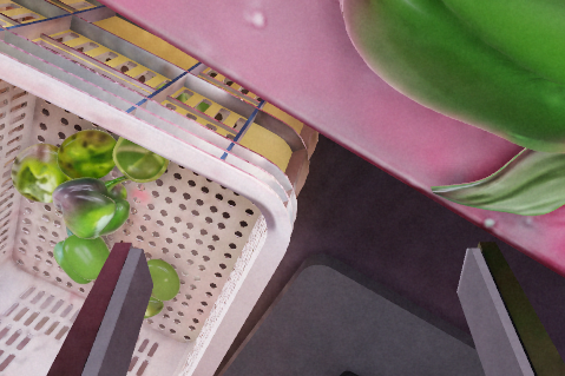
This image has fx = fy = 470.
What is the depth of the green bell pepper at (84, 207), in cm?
58.4
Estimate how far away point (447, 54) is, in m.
0.11
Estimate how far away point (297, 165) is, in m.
0.36
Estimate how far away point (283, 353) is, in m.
0.71
